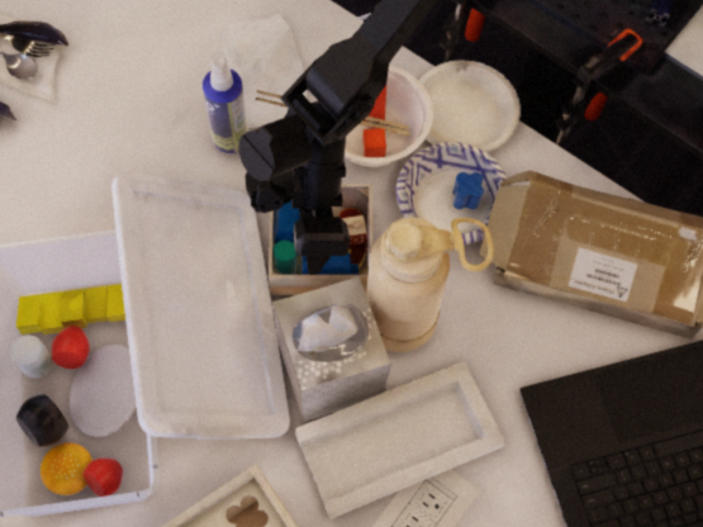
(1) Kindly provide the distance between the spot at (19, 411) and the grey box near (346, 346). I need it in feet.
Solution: 1.3ft
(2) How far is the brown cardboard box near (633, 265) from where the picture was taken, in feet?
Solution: 4.5ft
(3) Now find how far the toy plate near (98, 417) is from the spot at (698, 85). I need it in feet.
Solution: 2.8ft
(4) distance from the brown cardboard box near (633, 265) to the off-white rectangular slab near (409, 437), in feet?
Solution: 1.2ft
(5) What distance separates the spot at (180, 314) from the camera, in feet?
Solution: 4.3ft
